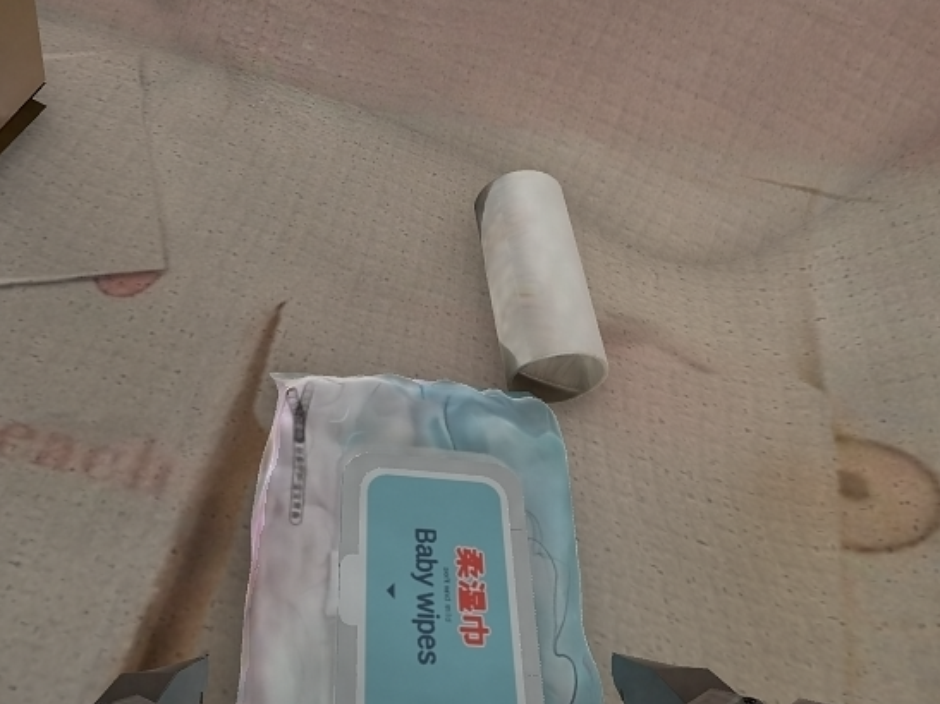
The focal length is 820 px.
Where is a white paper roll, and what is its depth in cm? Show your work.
Pixel: (549, 263)
Edge pixels: (516, 171), (562, 401)
Span in pixels = √((562 − 516)² + (401 − 171)²) = 235 px
Actual span ≈ 10.6 cm
Depth = focal length × actual span ÷ span in pixels = 820 × 10.6 ÷ 235 = 37.0 cm
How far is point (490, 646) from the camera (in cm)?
25.2
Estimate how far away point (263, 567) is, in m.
0.256
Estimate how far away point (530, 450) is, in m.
0.295
